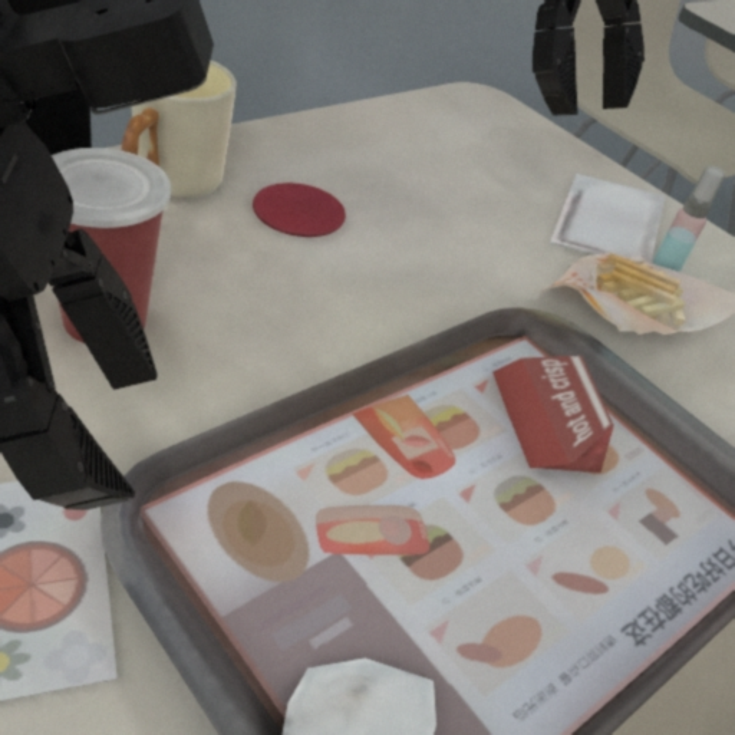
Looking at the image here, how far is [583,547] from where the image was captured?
1.881 ft

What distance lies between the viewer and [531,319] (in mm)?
731

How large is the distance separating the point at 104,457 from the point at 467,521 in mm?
260

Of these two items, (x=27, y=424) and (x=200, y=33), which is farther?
(x=27, y=424)

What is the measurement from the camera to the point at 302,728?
0.424 metres

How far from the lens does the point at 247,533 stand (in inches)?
20.92

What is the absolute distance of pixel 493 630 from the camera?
1.682 ft

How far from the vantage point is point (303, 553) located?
52.8 cm

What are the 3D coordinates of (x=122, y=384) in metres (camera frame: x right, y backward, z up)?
(-0.141, -0.491, -0.010)

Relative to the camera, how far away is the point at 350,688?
452 mm

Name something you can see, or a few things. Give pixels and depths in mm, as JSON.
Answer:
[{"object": "small red packet", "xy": [379, 537], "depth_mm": 542}, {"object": "red round coaster", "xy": [287, 211], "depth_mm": 811}, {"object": "small bottle", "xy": [684, 244], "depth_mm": 831}, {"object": "red box", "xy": [553, 412], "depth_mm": 611}, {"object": "white paper napkins", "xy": [635, 223], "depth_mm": 920}]

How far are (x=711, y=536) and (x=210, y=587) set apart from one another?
1.155 ft

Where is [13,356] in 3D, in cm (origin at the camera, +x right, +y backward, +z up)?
(-14.8, -35.5, 0.4)

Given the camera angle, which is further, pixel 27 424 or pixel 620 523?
pixel 620 523

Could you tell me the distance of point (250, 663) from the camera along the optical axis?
1.540 ft

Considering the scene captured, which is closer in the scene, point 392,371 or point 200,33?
point 200,33

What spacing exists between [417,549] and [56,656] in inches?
8.68

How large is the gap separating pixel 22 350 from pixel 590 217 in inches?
26.94
